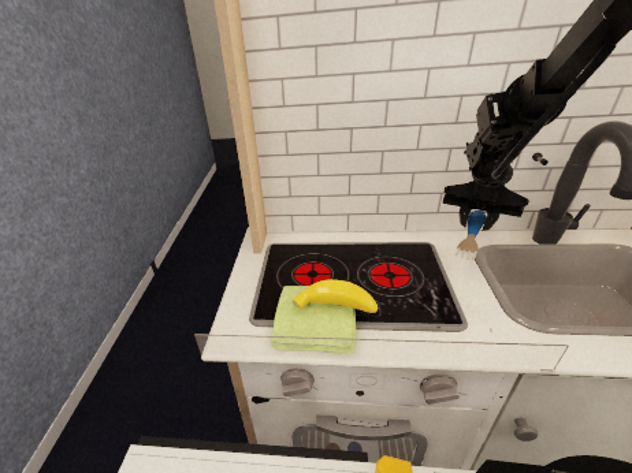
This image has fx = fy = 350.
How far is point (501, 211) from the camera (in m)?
0.474
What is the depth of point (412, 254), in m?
0.574
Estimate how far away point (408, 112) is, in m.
0.522
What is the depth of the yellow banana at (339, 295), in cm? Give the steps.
Physical size ≈ 9.2 cm
Endpoints: (301, 293), (371, 297)
Size in pixels = √((371 - 301)² + (297 - 293)²) = 70 px
Depth = focal length · physical size / size in pixels = 350 · 9.2 / 70 = 46.0 cm
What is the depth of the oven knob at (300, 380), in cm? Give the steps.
Physical size ≈ 4.3 cm
Endpoints: (281, 383), (314, 379)
Size in pixels = √((314 - 281)² + (383 - 379)²) = 33 px
Depth = focal length · physical size / size in pixels = 350 · 4.3 / 33 = 45.6 cm
